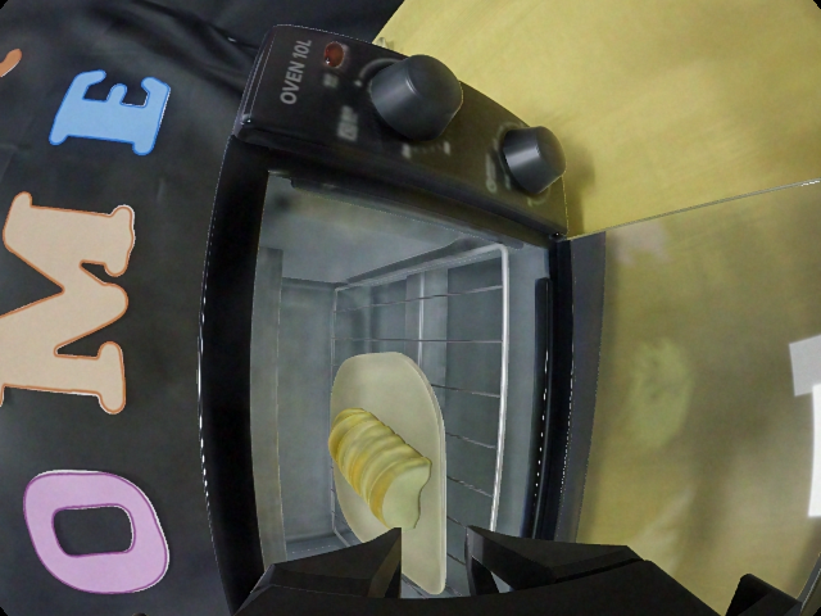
the yellow bread at (x=373, y=442) offset from gripper (L/R) (mm) ... 31 to the left
the silver wire rack at (x=506, y=298) offset from gripper (L/R) (mm) ... 36 to the right
the white plate at (x=370, y=376) offset from gripper (L/R) (mm) ... 37 to the left
the spot at pixel (x=416, y=431) offset from gripper (L/R) (mm) ... 5 to the left
the spot at pixel (x=468, y=254) offset from gripper (L/R) (mm) ... 22 to the right
the spot at pixel (x=526, y=380) offset from gripper (L/R) (mm) ... 60 to the right
tool tip to the silver wire rack at (x=506, y=298) along axis (mm) ... 37
